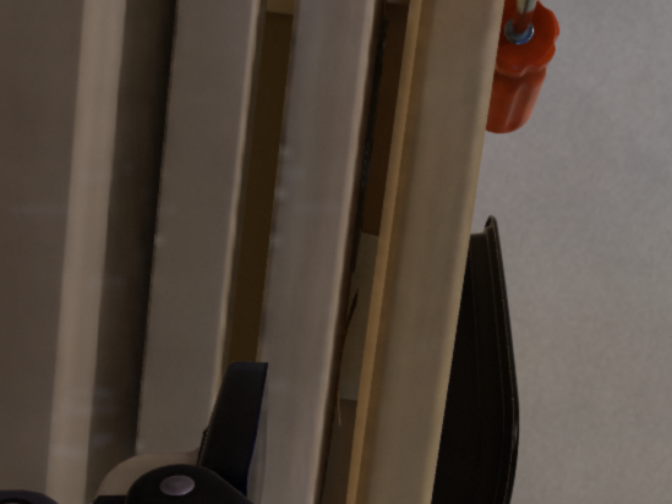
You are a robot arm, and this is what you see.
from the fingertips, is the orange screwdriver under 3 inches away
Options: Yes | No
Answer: No
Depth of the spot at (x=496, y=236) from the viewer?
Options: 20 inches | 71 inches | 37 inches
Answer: 20 inches
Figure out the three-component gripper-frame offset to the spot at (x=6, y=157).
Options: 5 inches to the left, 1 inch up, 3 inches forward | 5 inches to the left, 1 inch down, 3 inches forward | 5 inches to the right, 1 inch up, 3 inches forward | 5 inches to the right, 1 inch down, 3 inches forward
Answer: 5 inches to the left, 1 inch up, 3 inches forward
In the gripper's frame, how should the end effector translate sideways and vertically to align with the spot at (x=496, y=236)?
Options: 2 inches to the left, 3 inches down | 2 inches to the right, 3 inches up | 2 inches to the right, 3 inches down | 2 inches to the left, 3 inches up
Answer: 2 inches to the right, 3 inches down
